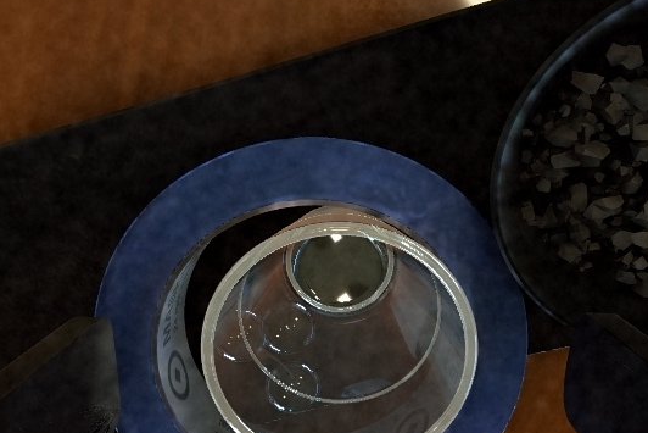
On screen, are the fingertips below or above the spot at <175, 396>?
Above.
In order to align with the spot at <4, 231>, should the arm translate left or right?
left
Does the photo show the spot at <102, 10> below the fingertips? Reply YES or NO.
NO.
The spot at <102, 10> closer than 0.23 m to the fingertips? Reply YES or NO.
YES.
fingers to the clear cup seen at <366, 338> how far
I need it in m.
0.029
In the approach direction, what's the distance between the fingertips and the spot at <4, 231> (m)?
0.033
